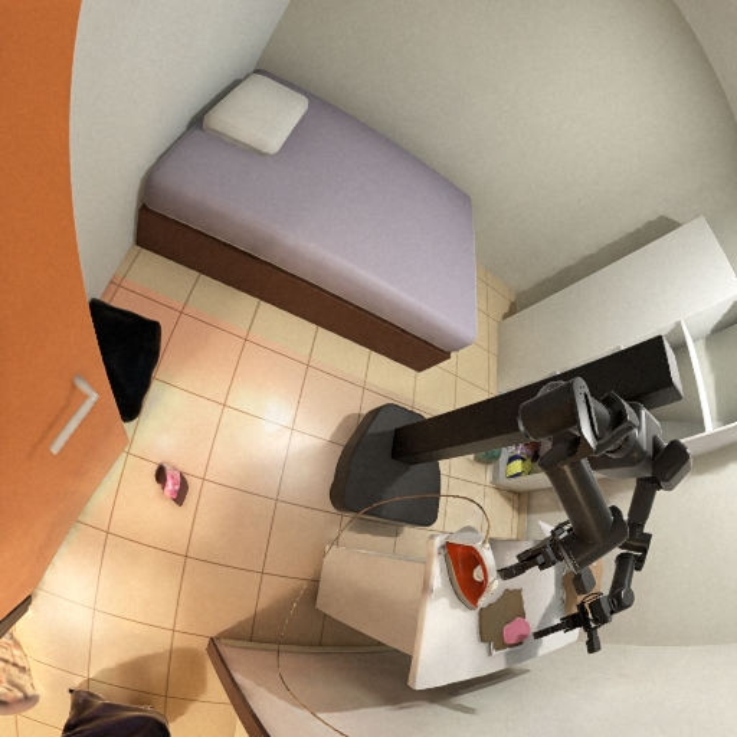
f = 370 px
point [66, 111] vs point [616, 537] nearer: point [66, 111]
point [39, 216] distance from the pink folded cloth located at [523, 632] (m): 1.45
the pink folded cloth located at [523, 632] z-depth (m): 0.93
